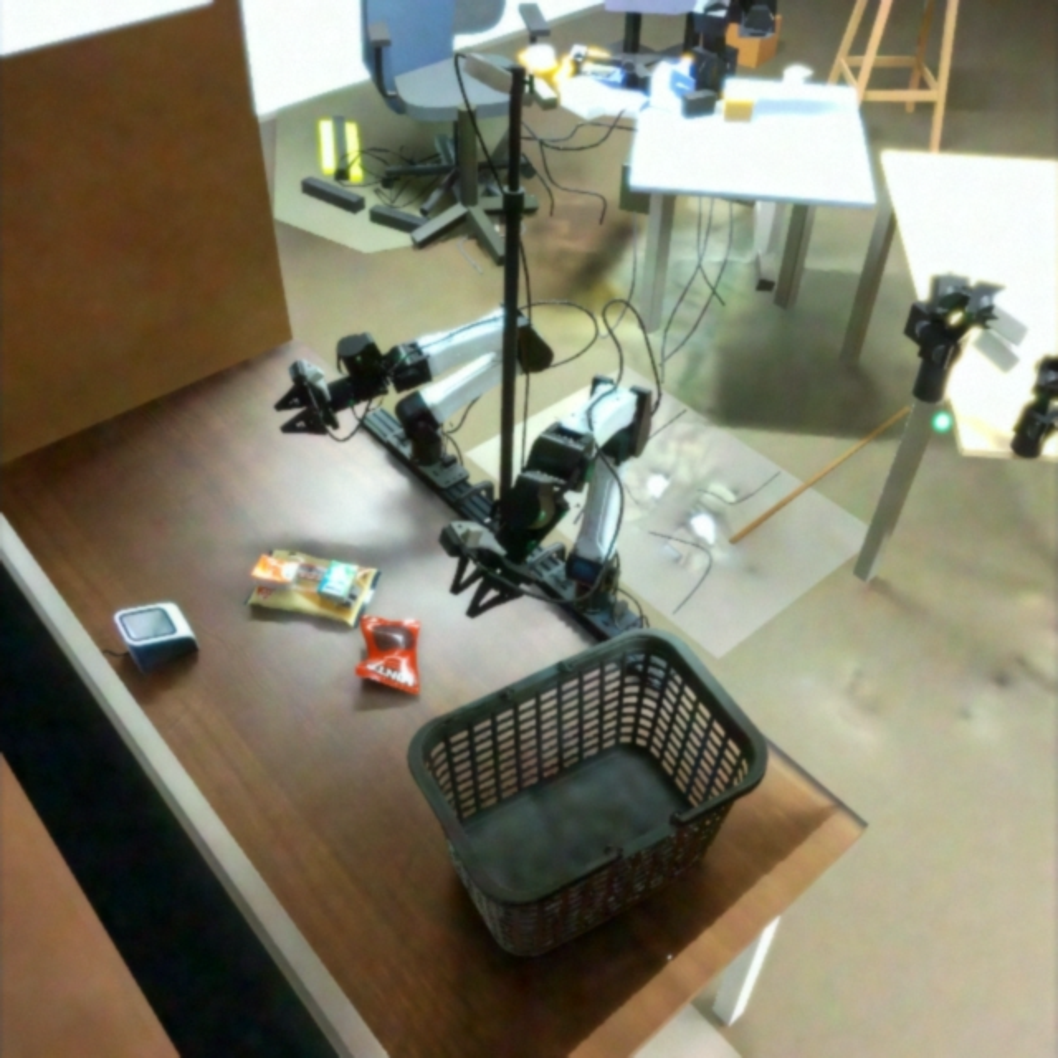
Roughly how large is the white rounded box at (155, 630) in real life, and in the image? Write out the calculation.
Real span ≈ 10.9 cm
Edges: (143, 606), (171, 663)
Apparent span = √((171 - 143)² + (663 - 606)²) = 64 px
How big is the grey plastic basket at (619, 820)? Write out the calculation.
Real span ≈ 44.2 cm
Edges: (449, 853), (745, 713)
Apparent span = √((745 - 449)² + (853 - 713)²) = 327 px
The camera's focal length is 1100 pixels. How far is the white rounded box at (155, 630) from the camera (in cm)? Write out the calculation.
Distance from the camera = focal length · real span / apparent span = 1100 · 10.9 / 64 = 187.3 cm
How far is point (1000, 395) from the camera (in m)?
2.47
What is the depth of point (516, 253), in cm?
168.8
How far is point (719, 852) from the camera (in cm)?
166.1
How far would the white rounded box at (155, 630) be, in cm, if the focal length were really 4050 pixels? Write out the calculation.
Distance from the camera = focal length · real span / apparent span = 4050 · 10.9 / 64 = 689.8 cm
